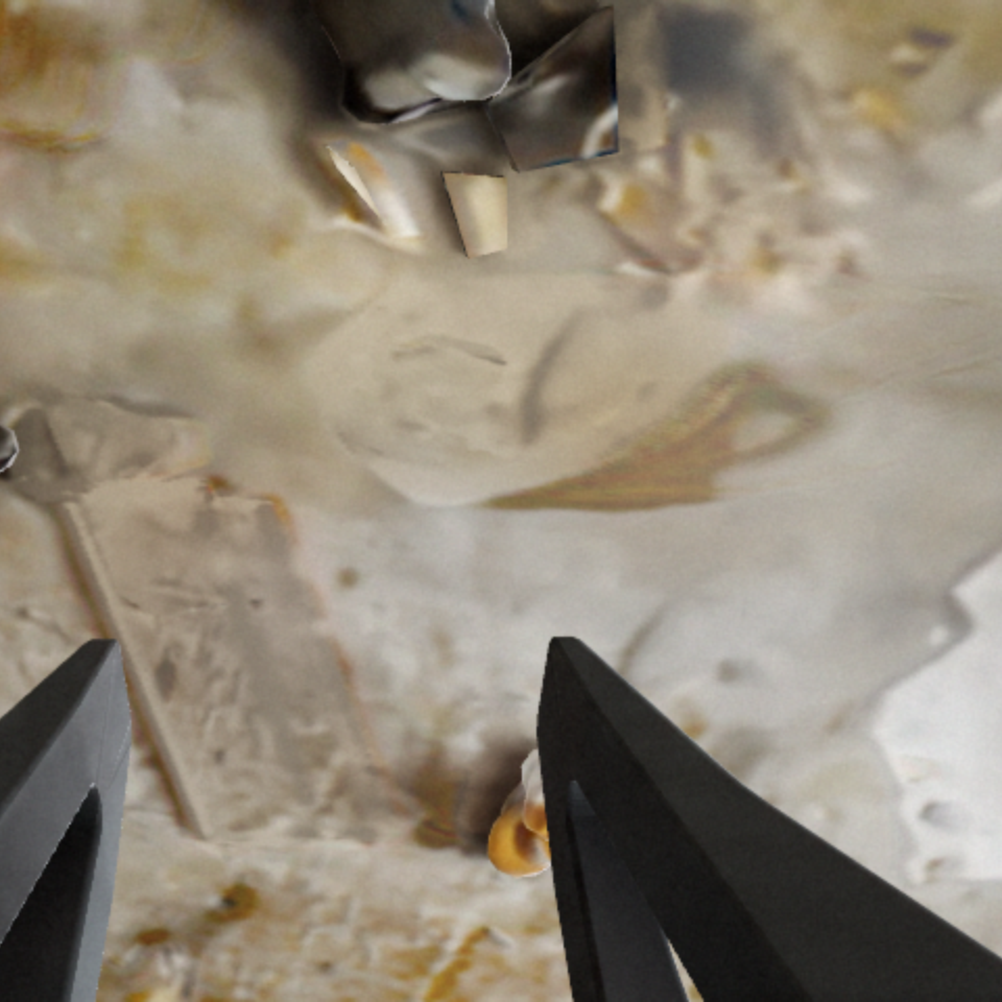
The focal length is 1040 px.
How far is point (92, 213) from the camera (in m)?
0.187
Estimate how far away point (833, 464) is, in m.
0.217
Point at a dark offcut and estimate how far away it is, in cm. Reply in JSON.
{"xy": [541, 132], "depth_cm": 18.0}
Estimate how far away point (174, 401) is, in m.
0.201
